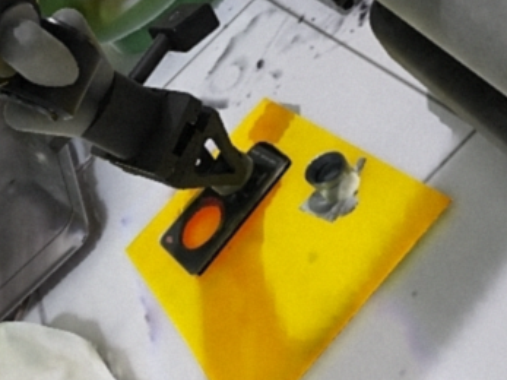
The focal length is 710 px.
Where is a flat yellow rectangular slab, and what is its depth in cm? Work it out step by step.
Pixel: (253, 345)
Endpoints: (187, 344), (355, 146)
Apparent size = √((355 − 187)² + (344 − 146)²) = 260 px
Physical size ≈ 20.6 cm
Depth = focal length × physical size / apparent size = 710 × 20.6 / 260 = 56.3 cm
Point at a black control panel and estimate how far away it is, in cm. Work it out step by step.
Pixel: (272, 167)
Endpoints: (176, 260), (276, 147)
Apparent size = √((276 − 176)² + (260 − 147)²) = 151 px
Physical size ≈ 12.9 cm
Depth = focal length × physical size / apparent size = 710 × 12.9 / 151 = 60.7 cm
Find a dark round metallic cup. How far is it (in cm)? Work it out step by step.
Pixel: (330, 192)
Endpoints: (325, 220), (337, 152)
Apparent size = √((337 − 325)² + (220 − 152)²) = 69 px
Physical size ≈ 5.5 cm
Depth = focal length × physical size / apparent size = 710 × 5.5 / 69 = 56.6 cm
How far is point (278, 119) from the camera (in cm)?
67.3
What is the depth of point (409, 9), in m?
0.382
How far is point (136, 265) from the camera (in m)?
0.657
